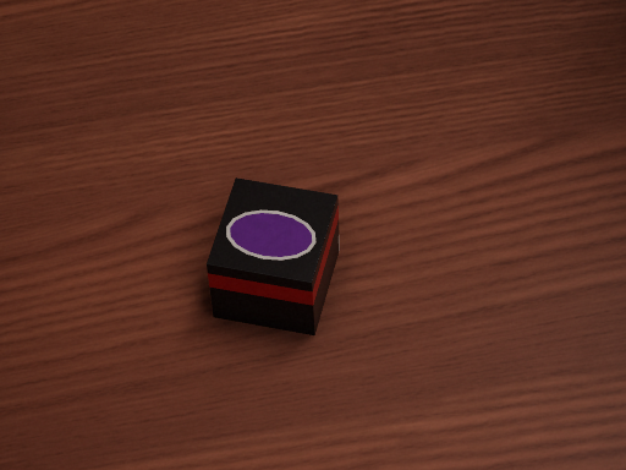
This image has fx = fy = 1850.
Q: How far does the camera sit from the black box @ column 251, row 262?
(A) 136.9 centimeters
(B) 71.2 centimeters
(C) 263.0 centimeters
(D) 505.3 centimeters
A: B
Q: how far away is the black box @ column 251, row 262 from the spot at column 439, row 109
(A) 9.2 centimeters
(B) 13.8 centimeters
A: B
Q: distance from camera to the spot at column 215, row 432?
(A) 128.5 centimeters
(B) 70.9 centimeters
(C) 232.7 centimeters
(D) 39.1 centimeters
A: B
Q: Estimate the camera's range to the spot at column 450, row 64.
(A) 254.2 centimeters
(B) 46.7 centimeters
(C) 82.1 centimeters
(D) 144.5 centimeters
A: C
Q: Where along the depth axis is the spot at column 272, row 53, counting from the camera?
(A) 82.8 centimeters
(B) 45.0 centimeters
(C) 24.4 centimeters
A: A
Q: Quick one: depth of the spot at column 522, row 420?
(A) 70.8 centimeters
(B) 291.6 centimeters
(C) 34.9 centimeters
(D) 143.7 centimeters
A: A
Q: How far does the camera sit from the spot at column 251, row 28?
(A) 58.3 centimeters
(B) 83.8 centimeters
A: B
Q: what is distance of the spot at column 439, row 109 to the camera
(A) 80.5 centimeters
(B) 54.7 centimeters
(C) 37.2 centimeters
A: A
